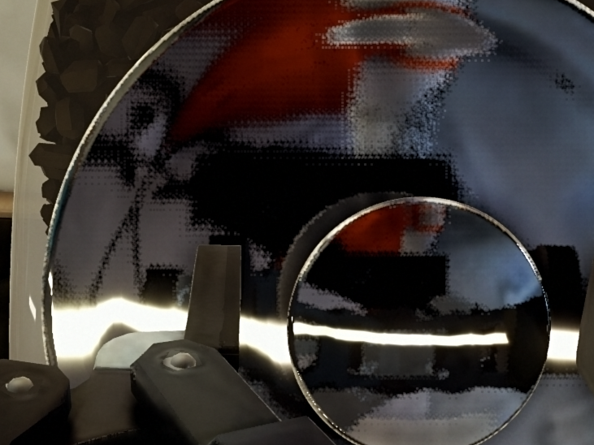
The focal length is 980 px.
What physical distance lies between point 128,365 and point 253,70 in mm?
66

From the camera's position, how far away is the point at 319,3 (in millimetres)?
172

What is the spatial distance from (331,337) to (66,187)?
0.055 m

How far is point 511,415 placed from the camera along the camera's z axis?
157 mm

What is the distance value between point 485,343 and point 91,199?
72mm

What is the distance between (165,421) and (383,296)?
54 millimetres

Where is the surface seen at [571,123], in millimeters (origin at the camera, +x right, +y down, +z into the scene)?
(49, -18, 176)

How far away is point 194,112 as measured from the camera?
17.1 cm

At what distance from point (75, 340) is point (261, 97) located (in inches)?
2.15

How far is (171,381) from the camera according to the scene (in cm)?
11.3

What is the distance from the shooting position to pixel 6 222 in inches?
15.52

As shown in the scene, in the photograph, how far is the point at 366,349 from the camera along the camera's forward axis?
0.501 feet

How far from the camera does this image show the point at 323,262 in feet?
0.502

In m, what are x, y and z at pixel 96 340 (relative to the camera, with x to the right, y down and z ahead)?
(-0.036, 0.021, 0.173)

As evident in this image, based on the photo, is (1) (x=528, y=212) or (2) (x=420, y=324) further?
(1) (x=528, y=212)

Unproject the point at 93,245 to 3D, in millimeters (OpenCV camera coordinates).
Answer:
(-36, 4, 172)

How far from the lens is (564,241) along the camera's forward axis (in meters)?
0.176

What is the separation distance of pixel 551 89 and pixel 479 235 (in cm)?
3.7

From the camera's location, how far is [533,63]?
175 mm

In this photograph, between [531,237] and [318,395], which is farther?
[531,237]
